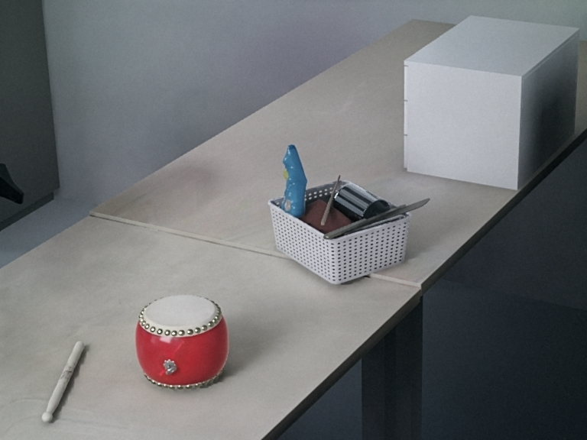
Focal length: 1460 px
**How long would a straight line from the large table knife at (394, 213) to the blue snack bag at (293, 193) be? Answer in feet. Digits only.**
0.6

**What's the depth of the large table knife at (394, 213) in this frame? Answer in feet. Digits only.**
8.2

**Tell me the distance from the viewpoint to the red drum at (172, 345). Answer in feet. Digits only.**
7.0

**Depth to the white basket at (274, 202), please. Answer in feet. Digits only.**
8.5

**What is the distance between the camera and the surface at (40, 335)? Answer in feet. Digits only.**
7.7

**Depth reading at the blue snack bag at (293, 193)? Answer in feet. Digits only.**
8.3

**The surface at (40, 339): more than 10 ft from the lens or not? True or false?**
False

**Which one is farther, camera-wise: the surface at (266, 261) or the surface at (63, 394)?**
surface at (266, 261)

